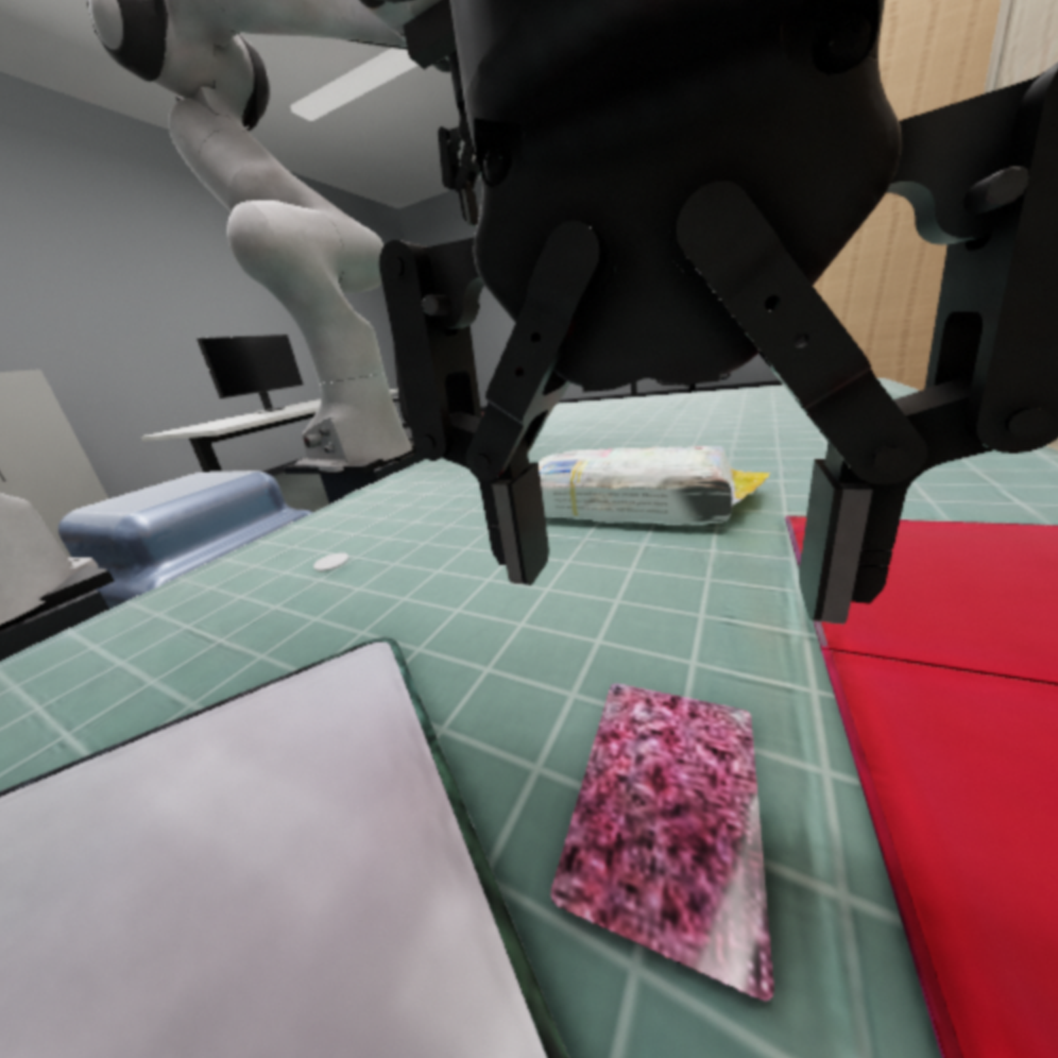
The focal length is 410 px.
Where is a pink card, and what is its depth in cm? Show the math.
Location: (658, 832)
Opposite edges: (658, 954), (730, 706)
Apparent size = √((730 - 658)² + (954 - 706)²) = 258 px
Physical size ≈ 8.6 cm
Depth = focal length × physical size / apparent size = 410 × 8.6 / 258 = 13.7 cm
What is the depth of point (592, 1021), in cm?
10.0
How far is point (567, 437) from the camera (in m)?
0.704
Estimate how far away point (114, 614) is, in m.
0.334
